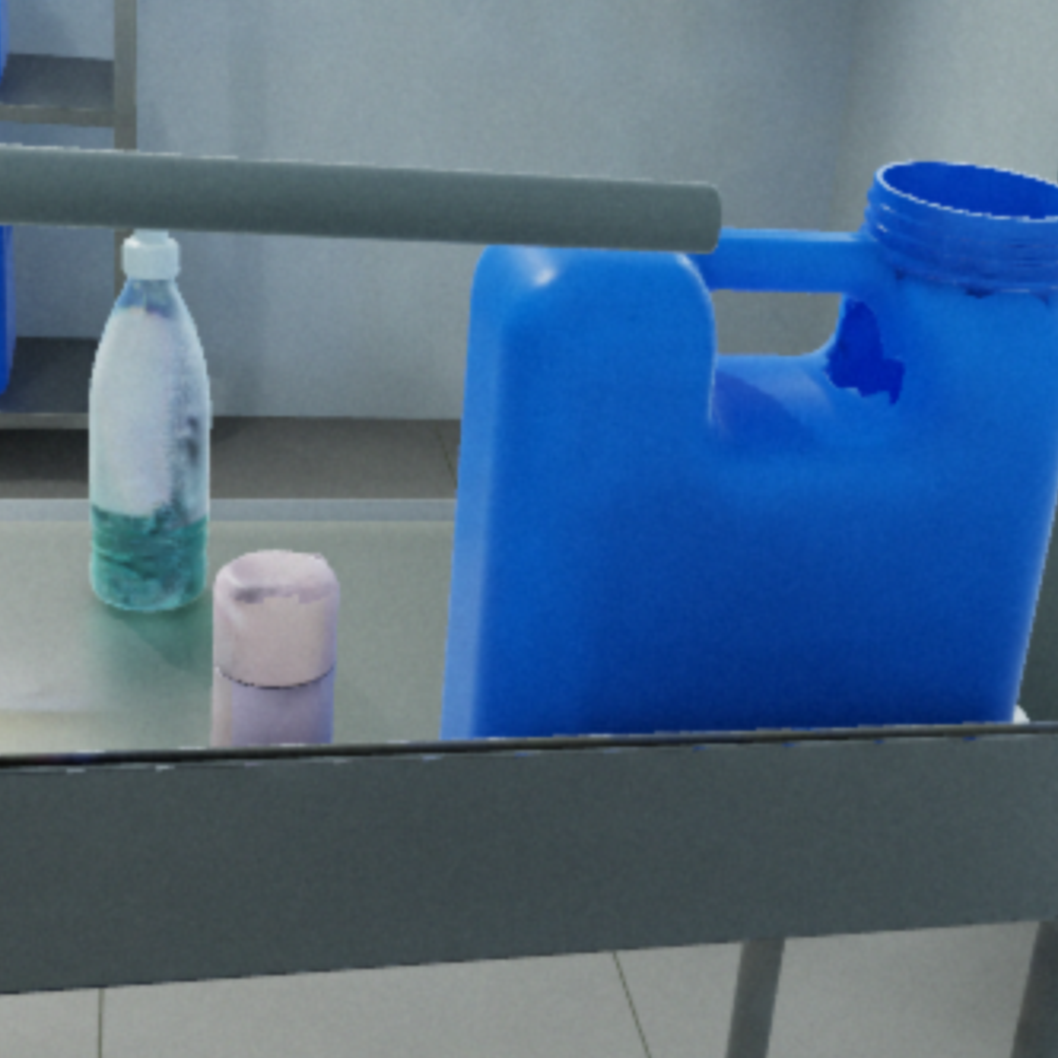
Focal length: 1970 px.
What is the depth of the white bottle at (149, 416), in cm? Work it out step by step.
Real span ≈ 22.6 cm
Edges: (149, 279), (149, 609)
Span in pixels = 609 − 279 = 330 px
Depth = focal length × real span / span in pixels = 1970 × 22.6 / 330 = 134.9 cm
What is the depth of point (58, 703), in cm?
122.1
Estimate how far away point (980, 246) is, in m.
1.023
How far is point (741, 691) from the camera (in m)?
1.051
